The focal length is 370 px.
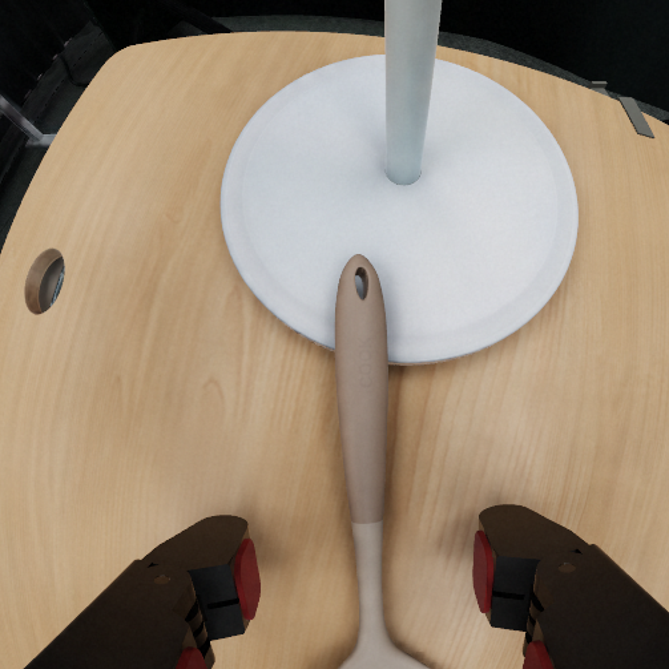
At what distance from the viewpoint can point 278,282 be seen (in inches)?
7.21

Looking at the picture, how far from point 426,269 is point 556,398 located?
0.10m

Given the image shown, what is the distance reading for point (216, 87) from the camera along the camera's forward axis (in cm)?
22.7

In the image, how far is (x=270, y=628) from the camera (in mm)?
163

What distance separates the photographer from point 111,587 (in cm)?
8.9

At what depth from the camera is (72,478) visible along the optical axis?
19.0 centimetres

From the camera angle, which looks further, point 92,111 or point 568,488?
point 92,111

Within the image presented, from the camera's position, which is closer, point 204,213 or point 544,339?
point 544,339

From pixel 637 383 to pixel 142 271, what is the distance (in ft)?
0.99

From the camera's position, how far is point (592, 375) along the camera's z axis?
0.546 ft

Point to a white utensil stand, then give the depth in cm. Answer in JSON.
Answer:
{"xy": [346, 161], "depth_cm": 18.9}

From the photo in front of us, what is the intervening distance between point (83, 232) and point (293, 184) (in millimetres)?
162

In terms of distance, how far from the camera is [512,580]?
0.343ft

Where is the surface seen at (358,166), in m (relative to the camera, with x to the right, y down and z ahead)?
(0.012, -0.091, 0.188)

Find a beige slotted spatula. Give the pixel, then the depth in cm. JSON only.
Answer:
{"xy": [359, 399], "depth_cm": 15.2}

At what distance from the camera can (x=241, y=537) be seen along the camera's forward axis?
5.52 inches

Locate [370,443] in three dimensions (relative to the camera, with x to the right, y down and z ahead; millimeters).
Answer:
(15, 46, 152)

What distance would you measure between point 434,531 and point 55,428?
0.24m

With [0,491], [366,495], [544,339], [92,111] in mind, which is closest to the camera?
[366,495]
